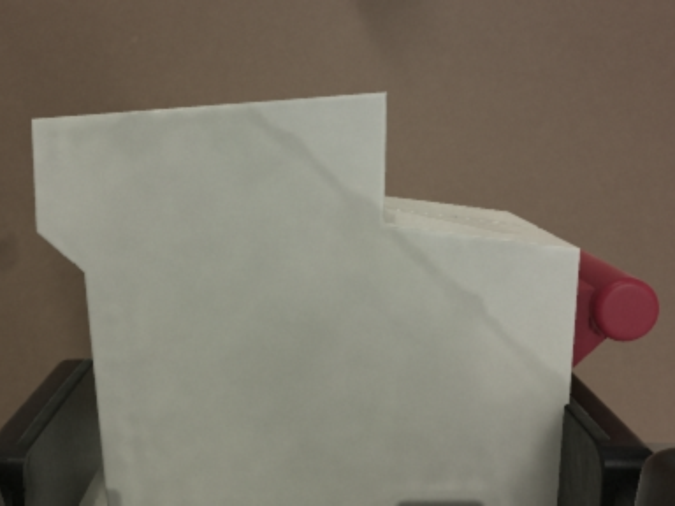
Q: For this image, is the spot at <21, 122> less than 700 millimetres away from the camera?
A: yes
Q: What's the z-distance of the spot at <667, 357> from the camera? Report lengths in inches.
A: Looks like 10.7 inches.
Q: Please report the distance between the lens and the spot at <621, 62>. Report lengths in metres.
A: I'd say 0.309 metres.
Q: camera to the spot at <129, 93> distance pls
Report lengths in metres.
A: Maybe 0.332 metres.
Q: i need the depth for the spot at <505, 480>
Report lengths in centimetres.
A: Estimated at 10.5 centimetres.
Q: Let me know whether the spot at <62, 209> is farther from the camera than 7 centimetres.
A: yes
